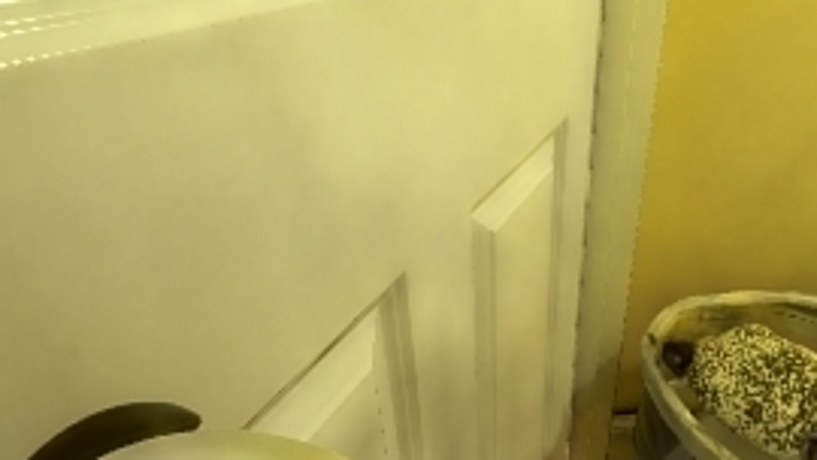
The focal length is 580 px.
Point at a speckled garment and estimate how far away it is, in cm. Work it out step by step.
Position in the image: (776, 397)
Opposite edges: (760, 447), (806, 348)
Size in the image = sqrt((806 - 760)**2 + (447 - 348)**2) = 109 px
Actual size ~ 16.6 cm
Distance from the camera = focal length * actual size / size in the image = 580 * 16.6 / 109 = 88.3 cm
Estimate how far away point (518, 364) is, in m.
0.675
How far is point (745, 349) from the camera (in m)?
0.892
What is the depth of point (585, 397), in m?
1.019
